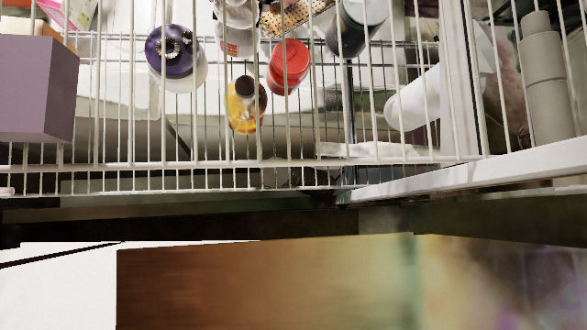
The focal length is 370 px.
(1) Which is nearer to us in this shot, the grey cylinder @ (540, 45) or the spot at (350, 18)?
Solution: Going with the grey cylinder @ (540, 45).
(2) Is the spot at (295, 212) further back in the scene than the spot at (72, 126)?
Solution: yes
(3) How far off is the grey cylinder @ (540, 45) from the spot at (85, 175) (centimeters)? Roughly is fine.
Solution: It's about 192 cm.
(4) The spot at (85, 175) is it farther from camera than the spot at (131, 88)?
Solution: yes
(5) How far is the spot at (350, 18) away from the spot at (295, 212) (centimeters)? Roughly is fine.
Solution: I get 139 cm.
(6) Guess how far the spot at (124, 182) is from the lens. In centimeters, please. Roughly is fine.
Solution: Roughly 179 cm from the viewpoint.
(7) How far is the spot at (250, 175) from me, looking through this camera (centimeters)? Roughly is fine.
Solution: 187 cm or so.
